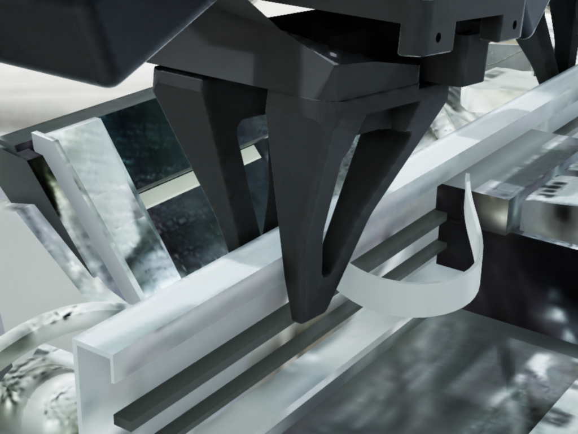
The distance between the camera and pixel column 498, row 160 comes out to 16.9 inches.
The distance from pixel column 524, row 191 to pixel column 388, row 79 is 5.3 inches.
Pixel column 175, row 377 lies at roughly 11.6 inches from the camera.
The picture puts pixel column 42, row 402 at a depth of 11.3 inches.
